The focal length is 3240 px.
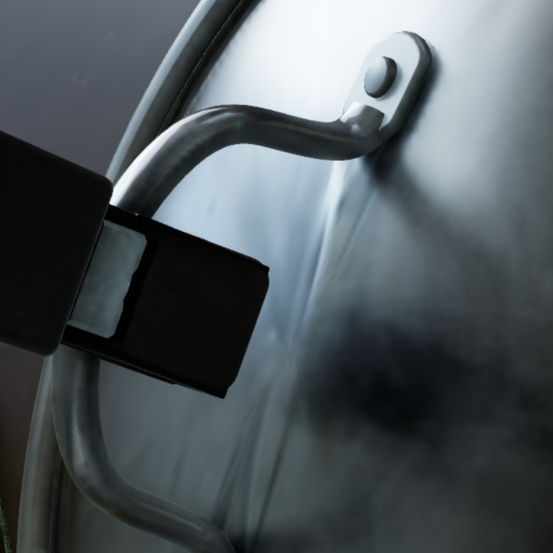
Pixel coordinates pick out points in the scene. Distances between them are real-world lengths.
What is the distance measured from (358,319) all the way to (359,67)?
49mm

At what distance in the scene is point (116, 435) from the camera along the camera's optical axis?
0.57 meters

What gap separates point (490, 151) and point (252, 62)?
0.285ft

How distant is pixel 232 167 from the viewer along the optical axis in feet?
1.83

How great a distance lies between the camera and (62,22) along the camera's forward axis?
79.3cm

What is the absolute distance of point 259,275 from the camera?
0.50m

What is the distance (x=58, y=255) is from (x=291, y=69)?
0.369ft

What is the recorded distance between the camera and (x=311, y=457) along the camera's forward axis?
50.5 cm

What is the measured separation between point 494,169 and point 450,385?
3.4 centimetres

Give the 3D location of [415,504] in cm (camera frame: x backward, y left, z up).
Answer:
(-48.2, -2.1, -3.4)

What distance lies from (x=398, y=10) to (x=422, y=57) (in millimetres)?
19

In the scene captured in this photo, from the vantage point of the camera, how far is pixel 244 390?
527 millimetres

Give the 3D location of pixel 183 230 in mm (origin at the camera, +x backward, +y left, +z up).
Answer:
(-568, 16, 8)

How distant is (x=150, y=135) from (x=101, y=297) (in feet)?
0.42

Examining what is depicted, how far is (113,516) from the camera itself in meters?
0.51

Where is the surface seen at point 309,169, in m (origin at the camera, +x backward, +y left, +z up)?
(-0.532, -0.005, 0.018)

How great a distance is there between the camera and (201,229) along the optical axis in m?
0.56

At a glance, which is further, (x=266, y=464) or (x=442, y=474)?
(x=266, y=464)

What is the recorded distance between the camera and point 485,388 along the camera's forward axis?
0.48 metres
